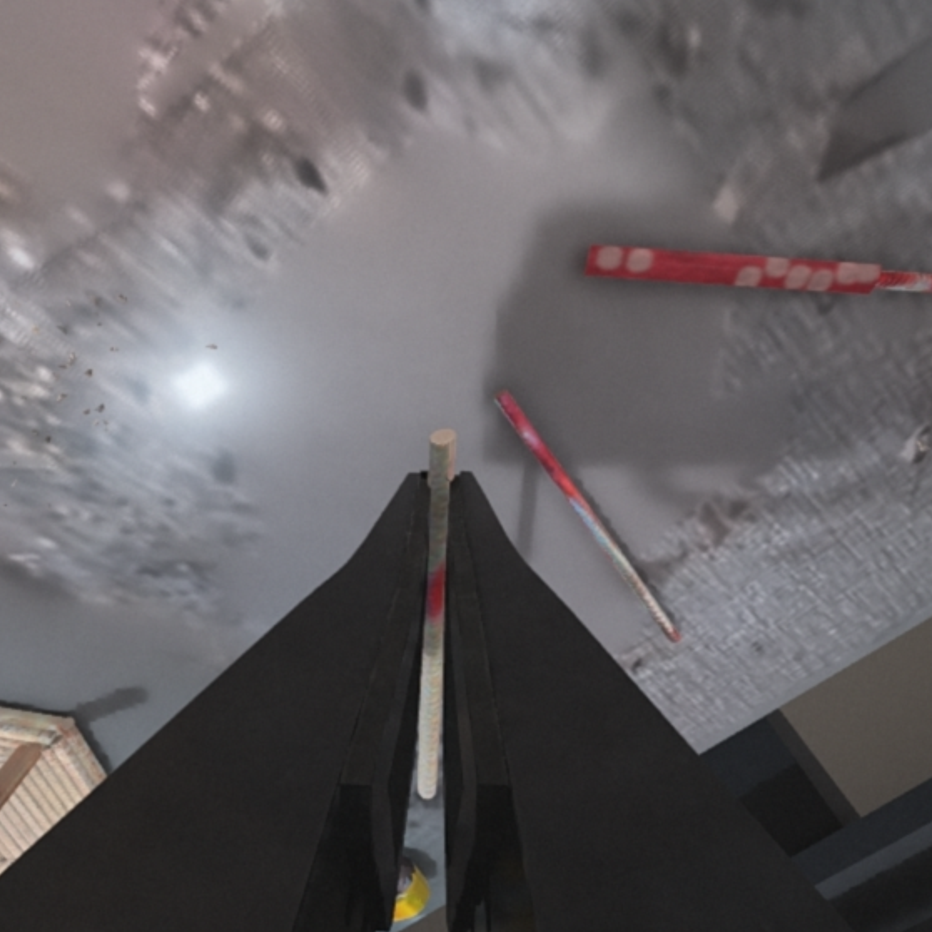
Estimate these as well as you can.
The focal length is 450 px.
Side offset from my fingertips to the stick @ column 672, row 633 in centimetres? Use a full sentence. The side offset from the fingertips to the stick @ column 672, row 633 works out to 8.9 cm to the right.
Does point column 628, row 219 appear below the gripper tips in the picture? No.
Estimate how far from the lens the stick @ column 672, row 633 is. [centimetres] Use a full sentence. The camera is separated from the stick @ column 672, row 633 by 17.3 cm.
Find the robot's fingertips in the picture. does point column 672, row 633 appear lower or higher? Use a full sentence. In the picture, point column 672, row 633 appears lower than the robot's fingertips.
